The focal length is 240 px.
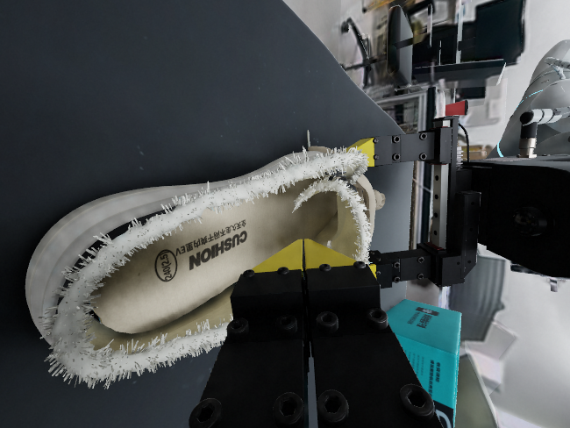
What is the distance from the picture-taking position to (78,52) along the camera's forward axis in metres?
0.11

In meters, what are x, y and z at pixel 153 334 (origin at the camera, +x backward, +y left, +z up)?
(-0.128, 0.064, -0.058)

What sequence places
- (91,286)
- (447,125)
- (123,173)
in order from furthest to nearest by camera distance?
(447,125) > (123,173) > (91,286)

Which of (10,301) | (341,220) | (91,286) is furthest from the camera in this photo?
(341,220)

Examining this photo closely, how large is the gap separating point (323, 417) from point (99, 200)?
0.13 m

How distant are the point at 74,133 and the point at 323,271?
0.13 meters

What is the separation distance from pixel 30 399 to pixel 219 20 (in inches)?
9.08

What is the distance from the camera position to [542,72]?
0.45 metres

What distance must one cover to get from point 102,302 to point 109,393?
0.07 m

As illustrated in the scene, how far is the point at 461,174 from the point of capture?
6.91 inches

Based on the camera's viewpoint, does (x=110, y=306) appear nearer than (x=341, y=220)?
Yes

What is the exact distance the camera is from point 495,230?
16.2cm

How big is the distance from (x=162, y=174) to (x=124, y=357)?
0.306 ft

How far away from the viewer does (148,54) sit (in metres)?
0.14

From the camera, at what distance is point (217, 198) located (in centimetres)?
10.9

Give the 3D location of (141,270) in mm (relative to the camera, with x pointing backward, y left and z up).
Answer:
(-125, 69, -27)

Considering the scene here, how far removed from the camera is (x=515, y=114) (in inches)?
15.63

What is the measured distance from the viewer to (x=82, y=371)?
9.0cm

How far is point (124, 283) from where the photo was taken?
120 millimetres

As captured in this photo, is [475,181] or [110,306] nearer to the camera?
[110,306]

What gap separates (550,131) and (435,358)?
0.36 metres

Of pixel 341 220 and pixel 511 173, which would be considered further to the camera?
pixel 341 220

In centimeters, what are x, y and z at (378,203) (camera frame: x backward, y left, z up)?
(-19.8, -7.9, 0.9)
